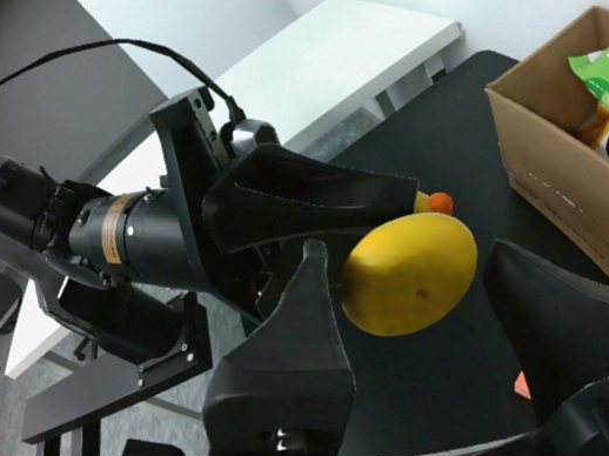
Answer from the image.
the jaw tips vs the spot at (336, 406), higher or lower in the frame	higher
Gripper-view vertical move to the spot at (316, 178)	up
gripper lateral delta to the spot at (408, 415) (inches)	right: 3.0
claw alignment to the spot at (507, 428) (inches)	right: 6.0 and down: 8.2
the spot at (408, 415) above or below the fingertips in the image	below
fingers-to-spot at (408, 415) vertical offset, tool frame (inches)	down: 9.5
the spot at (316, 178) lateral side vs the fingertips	left
